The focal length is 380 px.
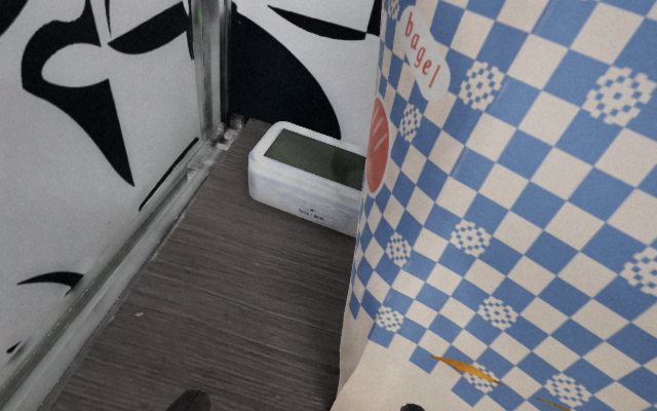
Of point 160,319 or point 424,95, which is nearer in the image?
point 424,95

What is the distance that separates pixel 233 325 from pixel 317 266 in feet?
0.27

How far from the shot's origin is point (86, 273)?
1.076 ft

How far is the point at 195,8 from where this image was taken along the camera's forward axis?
1.234 feet

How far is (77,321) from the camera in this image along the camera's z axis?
300 mm

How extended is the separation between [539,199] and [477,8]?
0.06 m

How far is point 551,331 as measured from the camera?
0.14 m

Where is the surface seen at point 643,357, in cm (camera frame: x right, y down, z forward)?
(9.7, 4.7, 11.8)

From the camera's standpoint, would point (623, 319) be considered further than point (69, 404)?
No

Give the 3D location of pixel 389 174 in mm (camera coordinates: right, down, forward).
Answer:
(26, -13, 164)

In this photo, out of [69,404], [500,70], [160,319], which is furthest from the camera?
[160,319]

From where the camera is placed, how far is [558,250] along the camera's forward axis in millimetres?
120

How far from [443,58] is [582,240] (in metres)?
0.07

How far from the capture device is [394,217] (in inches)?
6.37

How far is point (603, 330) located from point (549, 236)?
0.04 meters

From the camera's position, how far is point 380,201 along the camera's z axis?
17.2cm

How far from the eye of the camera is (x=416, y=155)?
0.15 m
